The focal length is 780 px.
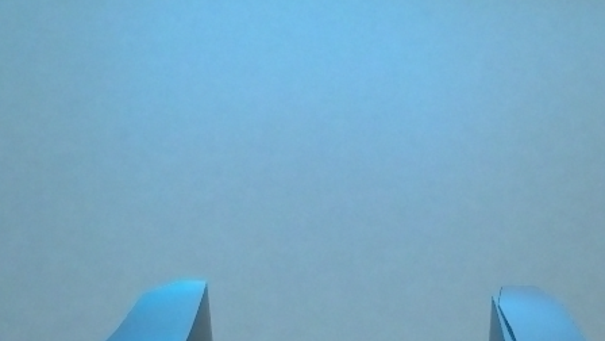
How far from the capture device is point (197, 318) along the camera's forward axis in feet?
0.451

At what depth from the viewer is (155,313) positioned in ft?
0.451

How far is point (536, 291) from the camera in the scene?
0.141m

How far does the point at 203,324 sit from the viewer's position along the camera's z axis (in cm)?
14.2

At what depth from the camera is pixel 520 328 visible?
0.129 m

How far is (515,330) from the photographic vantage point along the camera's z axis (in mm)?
128

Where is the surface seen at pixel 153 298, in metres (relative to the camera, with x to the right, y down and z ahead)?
(-0.027, 0.023, 0.142)

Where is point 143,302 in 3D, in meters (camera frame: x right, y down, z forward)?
(-0.028, 0.024, 0.141)

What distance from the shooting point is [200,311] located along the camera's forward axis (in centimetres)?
14.0

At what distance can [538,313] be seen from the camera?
134mm

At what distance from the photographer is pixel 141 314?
0.137 metres
